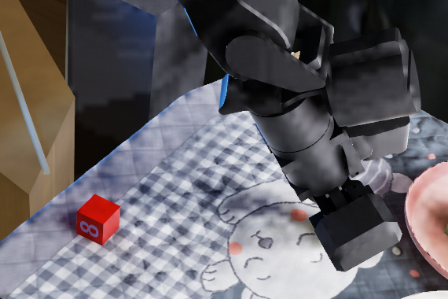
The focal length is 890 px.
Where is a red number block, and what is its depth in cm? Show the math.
Position in the image: (98, 210)
Edges: (88, 239), (107, 200)
Apparent size = √((107 - 88)² + (239 - 200)²) = 43 px
Actual size ≈ 3.9 cm
Distance from the camera = focal length · actual size / apparent size = 890 · 3.9 / 43 = 80.7 cm
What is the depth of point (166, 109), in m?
0.97
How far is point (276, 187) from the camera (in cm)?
90.3
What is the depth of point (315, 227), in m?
0.77
